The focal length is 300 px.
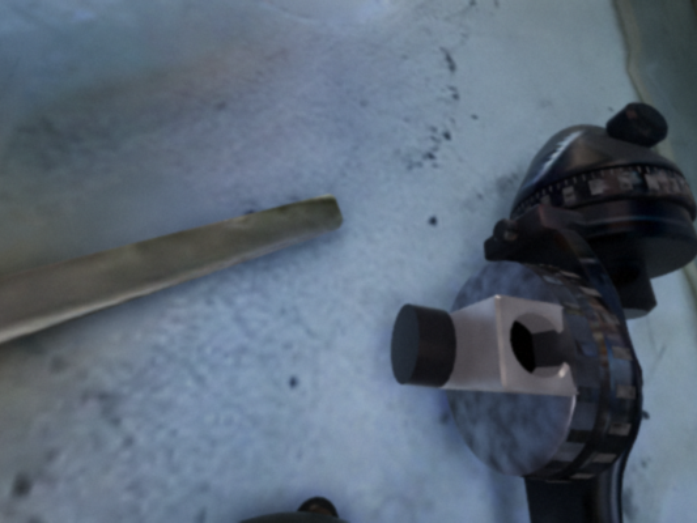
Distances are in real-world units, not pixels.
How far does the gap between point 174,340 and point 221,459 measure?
0.03 meters

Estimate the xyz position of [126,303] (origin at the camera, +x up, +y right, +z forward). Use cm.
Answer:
(-0.9, -5.0, 7.0)

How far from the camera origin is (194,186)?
8.1 centimetres

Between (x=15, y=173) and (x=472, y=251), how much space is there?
0.396 feet

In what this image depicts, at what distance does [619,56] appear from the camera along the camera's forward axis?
15.5 centimetres

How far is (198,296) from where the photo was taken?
2.90 inches

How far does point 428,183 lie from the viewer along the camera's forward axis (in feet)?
0.33

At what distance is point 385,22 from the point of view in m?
0.12

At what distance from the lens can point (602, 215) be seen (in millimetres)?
66

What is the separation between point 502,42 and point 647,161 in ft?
0.33

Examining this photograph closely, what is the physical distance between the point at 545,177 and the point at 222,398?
97mm

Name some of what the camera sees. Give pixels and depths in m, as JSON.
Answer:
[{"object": "long file", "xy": [55, 303], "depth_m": 0.063}]

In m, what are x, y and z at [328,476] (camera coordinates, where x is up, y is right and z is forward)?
(-0.049, -0.004, 0.069)

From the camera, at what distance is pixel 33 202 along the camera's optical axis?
0.07 metres

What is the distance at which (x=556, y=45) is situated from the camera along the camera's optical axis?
0.14 meters

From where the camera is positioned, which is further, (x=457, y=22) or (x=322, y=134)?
(x=457, y=22)

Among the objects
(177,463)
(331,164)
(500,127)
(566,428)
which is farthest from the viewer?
(500,127)

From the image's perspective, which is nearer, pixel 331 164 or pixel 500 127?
pixel 331 164
